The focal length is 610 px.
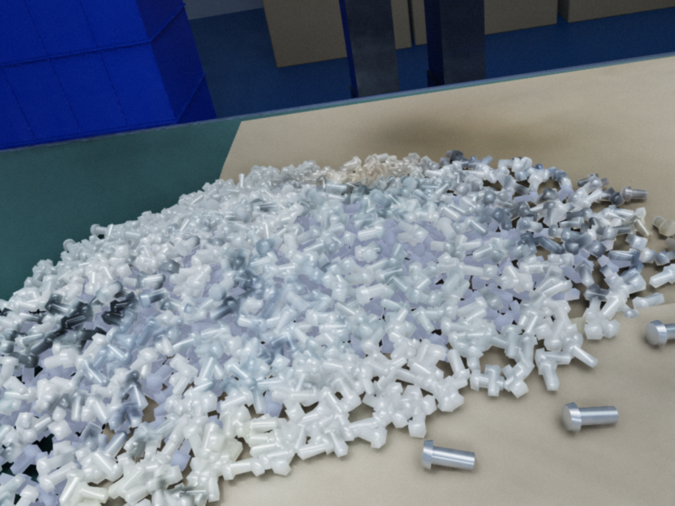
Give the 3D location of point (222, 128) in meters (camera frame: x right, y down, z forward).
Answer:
(-0.057, -0.062, 0.299)

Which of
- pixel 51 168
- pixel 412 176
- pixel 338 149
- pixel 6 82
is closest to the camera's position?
pixel 412 176

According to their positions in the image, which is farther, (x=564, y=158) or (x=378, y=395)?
(x=564, y=158)

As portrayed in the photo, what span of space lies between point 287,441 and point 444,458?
3.2cm

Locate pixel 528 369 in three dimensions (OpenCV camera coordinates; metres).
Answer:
(0.041, 0.025, 0.132)

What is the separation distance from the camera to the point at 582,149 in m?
0.219

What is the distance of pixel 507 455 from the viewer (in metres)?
0.119

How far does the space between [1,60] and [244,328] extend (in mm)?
1844

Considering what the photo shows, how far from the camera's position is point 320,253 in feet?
0.544

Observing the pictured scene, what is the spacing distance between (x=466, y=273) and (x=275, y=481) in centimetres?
7.2

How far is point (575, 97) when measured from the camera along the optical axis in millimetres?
255

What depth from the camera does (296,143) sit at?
26.2 centimetres

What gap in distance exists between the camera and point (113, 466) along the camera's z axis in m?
0.128

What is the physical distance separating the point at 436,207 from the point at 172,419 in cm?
9.5

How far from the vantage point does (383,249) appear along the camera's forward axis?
0.169 meters

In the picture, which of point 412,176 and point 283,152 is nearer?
point 412,176

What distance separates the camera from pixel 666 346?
135 millimetres

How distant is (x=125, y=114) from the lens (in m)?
1.756

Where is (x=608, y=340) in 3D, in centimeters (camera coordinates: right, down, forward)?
(6.2, 2.0, 13.9)

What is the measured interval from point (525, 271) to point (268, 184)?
0.100 m

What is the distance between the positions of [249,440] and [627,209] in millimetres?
133

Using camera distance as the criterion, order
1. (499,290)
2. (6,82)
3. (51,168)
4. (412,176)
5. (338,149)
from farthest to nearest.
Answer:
1. (6,82)
2. (51,168)
3. (338,149)
4. (412,176)
5. (499,290)
